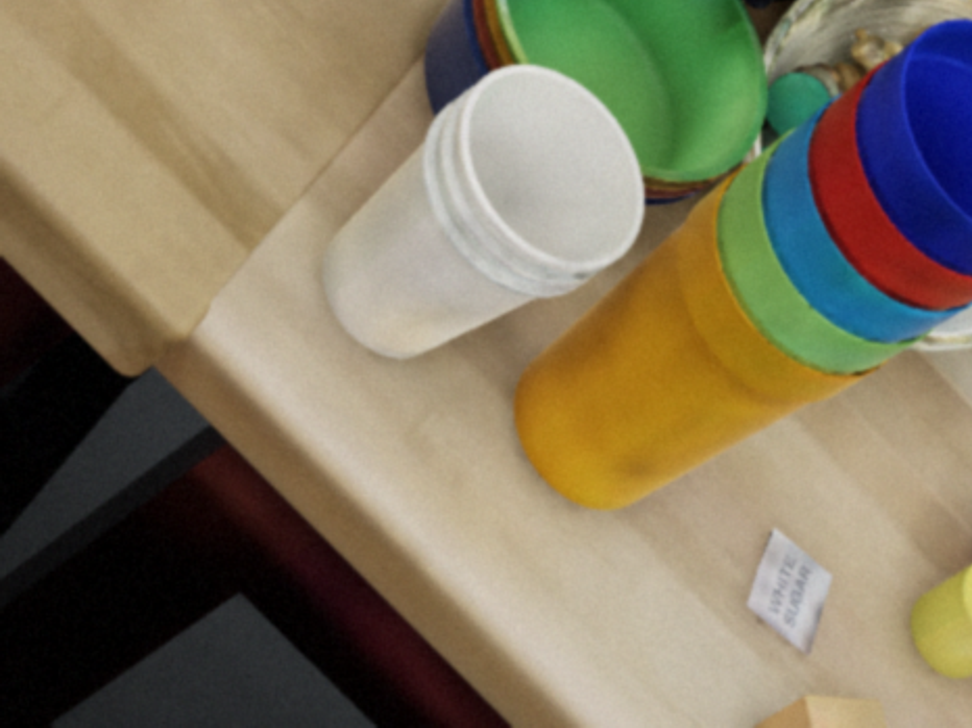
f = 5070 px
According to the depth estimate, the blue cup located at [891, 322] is 6 ft from the camera.
